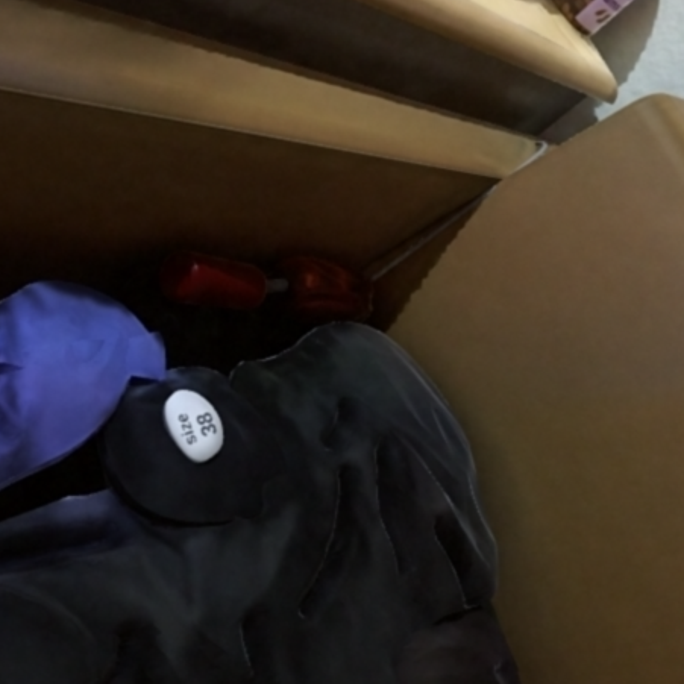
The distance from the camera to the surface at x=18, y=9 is 0.312 meters.
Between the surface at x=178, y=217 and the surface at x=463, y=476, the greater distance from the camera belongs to the surface at x=463, y=476.
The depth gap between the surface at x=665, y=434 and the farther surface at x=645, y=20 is 0.211 meters.
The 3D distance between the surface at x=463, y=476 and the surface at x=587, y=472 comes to 0.109 meters.
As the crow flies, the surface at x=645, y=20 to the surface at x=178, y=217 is 0.608 meters.
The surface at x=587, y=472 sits 0.542 meters from the camera.
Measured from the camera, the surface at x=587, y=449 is 0.543 meters away.
